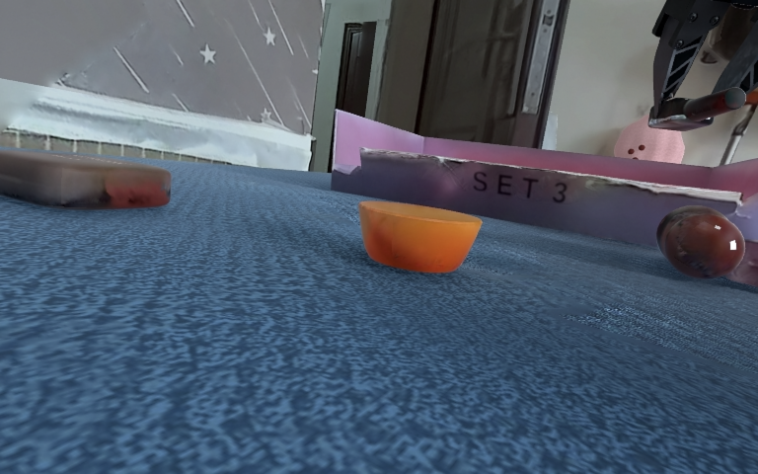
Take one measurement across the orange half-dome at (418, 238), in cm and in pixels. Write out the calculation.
True size ≈ 3.4 cm
Edge pixels: (361, 230), (471, 246)
Size in pixels = √((471 - 361)² + (246 - 230)²) = 111 px
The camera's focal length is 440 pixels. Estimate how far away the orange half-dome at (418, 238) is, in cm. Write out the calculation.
Distance = focal length × true size / size in pixels = 440 × 3.4 / 111 = 13.5 cm
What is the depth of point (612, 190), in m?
0.290
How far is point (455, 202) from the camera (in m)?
0.344
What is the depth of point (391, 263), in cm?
13.1
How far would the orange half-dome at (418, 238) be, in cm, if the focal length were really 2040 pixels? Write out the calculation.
Distance = focal length × true size / size in pixels = 2040 × 3.4 / 111 = 62.5 cm
